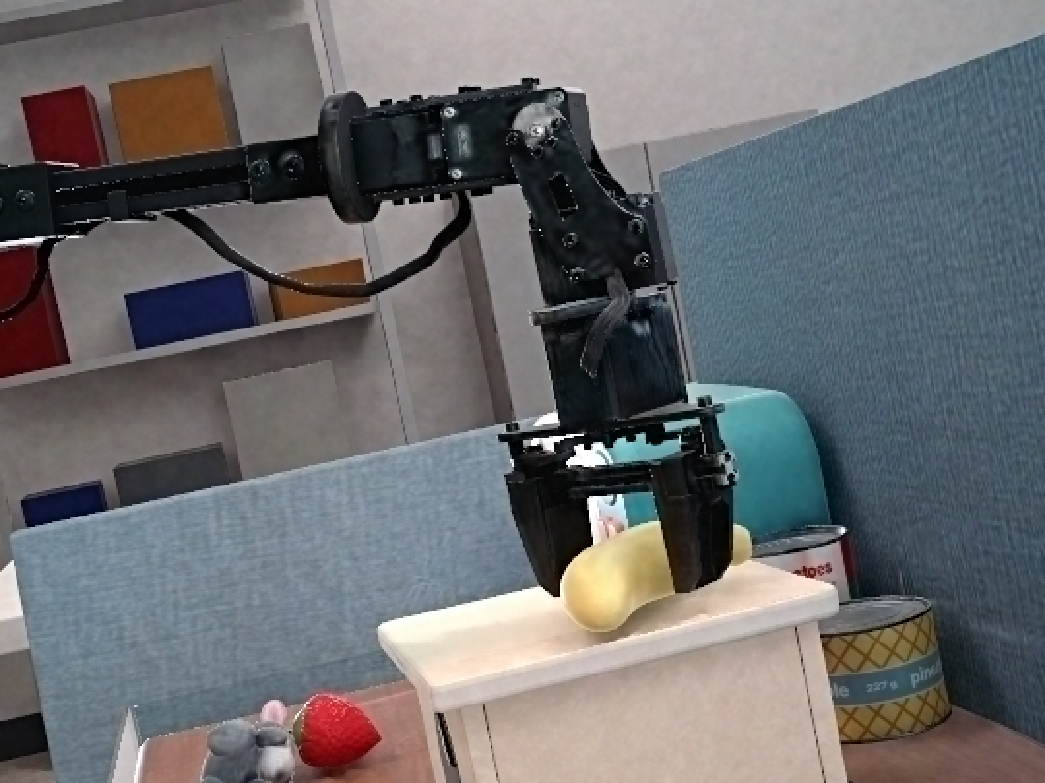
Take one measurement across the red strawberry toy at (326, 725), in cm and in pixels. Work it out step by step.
Actual size ≈ 3.9 cm
Opposite edges: (309, 699), (350, 761)
Size in pixels = sqrt((350 - 309)^2 + (761 - 699)^2) = 74 px
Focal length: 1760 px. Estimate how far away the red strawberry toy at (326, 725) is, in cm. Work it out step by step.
Depth = focal length * actual size / size in pixels = 1760 * 3.9 / 74 = 92.8 cm
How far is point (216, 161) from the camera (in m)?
0.661
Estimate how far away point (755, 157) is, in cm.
93.9
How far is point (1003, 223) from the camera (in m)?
0.673
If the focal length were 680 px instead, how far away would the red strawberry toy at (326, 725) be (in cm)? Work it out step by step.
Depth = focal length * actual size / size in pixels = 680 * 3.9 / 74 = 35.8 cm
